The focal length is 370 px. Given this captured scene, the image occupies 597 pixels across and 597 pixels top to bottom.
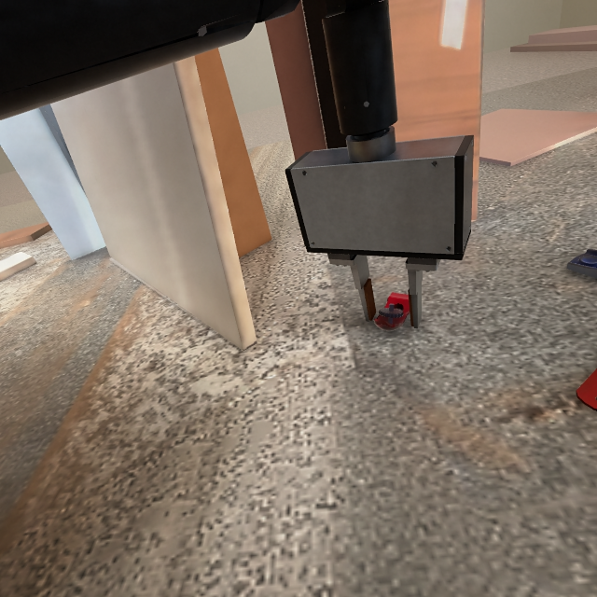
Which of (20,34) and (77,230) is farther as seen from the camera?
(77,230)

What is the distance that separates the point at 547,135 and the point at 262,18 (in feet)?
2.752

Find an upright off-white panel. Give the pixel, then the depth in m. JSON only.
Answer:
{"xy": [160, 113], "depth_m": 0.334}

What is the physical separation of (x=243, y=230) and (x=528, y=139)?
63.3 cm

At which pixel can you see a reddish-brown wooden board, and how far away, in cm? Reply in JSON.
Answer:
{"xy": [34, 231], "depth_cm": 102.8}

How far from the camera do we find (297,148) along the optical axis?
1.984ft

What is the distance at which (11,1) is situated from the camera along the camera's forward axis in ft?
0.325

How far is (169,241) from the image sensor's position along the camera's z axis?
0.454 m

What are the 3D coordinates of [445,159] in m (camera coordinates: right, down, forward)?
(0.100, -0.094, 0.253)

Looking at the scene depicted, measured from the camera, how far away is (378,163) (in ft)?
0.907

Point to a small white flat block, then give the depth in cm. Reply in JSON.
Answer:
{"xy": [13, 261], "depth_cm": 82.7}

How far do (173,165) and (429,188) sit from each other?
238 millimetres

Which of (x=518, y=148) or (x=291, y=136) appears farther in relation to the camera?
(x=518, y=148)

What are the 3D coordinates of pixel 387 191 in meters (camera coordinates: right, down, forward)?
(0.068, -0.082, 0.287)

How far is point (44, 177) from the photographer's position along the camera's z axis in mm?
731

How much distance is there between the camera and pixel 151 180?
418mm

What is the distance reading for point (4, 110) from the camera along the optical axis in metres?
0.119

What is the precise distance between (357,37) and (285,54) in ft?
1.172

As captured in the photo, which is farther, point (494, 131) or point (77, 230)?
point (494, 131)

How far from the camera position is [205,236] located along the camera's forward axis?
1.204ft

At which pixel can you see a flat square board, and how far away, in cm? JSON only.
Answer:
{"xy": [499, 131], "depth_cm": 87.6}
